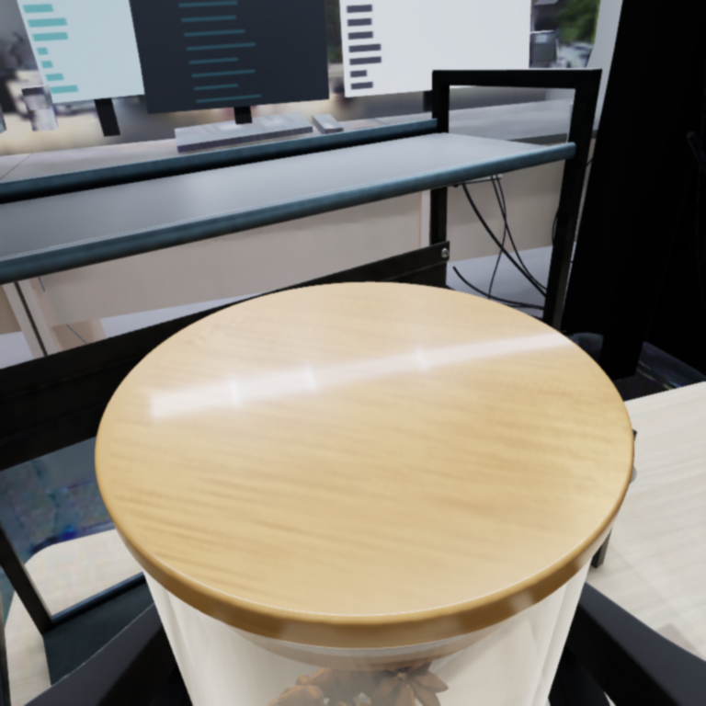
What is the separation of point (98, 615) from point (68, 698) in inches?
16.22

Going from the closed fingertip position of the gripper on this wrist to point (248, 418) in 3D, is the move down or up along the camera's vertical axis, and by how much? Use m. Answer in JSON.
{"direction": "up", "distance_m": 0.040}

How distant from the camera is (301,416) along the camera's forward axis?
2.66 inches

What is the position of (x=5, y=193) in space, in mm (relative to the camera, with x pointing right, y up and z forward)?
(-185, 85, 285)

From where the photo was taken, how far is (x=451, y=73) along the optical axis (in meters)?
0.39

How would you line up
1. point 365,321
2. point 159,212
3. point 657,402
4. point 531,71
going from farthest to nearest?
point 657,402
point 531,71
point 159,212
point 365,321

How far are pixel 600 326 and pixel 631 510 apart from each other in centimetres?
132.8

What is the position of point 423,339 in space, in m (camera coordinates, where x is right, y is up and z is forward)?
(0.011, 0.002, 0.083)

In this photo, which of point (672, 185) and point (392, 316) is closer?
point (392, 316)

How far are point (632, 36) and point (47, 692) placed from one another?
62.12 inches

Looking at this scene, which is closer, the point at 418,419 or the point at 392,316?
the point at 418,419

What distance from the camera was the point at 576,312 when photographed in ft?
5.33

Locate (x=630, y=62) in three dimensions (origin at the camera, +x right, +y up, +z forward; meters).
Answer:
(0.662, 0.695, 1.281)

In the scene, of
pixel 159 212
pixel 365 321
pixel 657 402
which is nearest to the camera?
pixel 365 321

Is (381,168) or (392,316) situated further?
(381,168)

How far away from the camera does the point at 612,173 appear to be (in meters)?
1.42

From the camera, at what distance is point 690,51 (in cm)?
124.1

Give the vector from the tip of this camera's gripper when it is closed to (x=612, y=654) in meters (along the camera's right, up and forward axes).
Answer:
(0.033, 0.007, -0.036)

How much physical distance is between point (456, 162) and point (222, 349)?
27.2 cm

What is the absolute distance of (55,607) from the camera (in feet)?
1.42

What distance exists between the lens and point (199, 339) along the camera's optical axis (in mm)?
85

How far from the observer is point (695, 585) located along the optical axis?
42.1cm

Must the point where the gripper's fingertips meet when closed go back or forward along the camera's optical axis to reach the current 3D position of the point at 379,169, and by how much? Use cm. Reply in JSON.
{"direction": "forward", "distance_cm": 20.0}

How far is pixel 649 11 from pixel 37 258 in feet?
4.98

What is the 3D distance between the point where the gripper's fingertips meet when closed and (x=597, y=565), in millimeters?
399

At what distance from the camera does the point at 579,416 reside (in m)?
0.07

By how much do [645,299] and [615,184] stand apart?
1.181ft
